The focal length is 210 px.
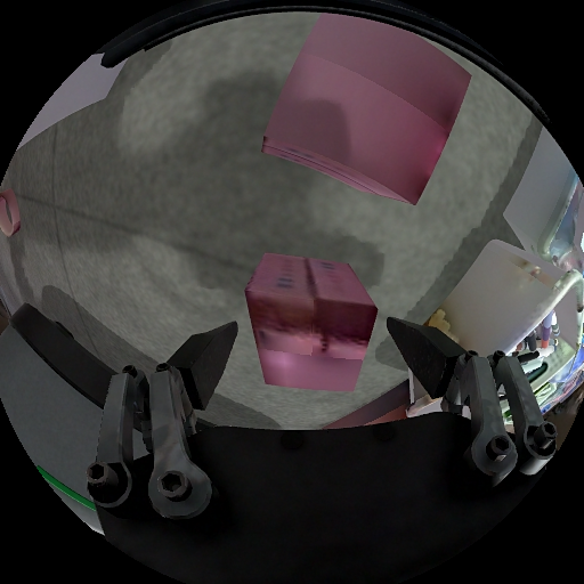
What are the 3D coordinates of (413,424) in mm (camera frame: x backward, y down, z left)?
(-36, 29, -27)

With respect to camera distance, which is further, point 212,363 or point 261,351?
point 261,351

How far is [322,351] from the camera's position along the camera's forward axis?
112 mm

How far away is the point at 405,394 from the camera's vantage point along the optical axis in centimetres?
21.9

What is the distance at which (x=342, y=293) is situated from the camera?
104mm

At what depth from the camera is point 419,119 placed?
0.051 metres

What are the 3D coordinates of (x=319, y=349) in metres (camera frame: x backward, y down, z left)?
(-0.111, 0.031, -0.015)

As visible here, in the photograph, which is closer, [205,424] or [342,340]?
[342,340]

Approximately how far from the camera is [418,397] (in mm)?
134

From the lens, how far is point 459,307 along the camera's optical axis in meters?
0.135

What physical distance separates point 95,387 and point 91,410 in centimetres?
2.8

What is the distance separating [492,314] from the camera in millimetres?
99

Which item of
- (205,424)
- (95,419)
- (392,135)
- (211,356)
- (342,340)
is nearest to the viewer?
(392,135)

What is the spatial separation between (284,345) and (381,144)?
0.103 meters

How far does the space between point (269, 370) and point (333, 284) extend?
6.4 centimetres

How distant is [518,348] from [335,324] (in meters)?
0.196

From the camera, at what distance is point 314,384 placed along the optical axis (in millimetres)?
132

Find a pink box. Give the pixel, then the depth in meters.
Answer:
[322,300], 0.094 meters
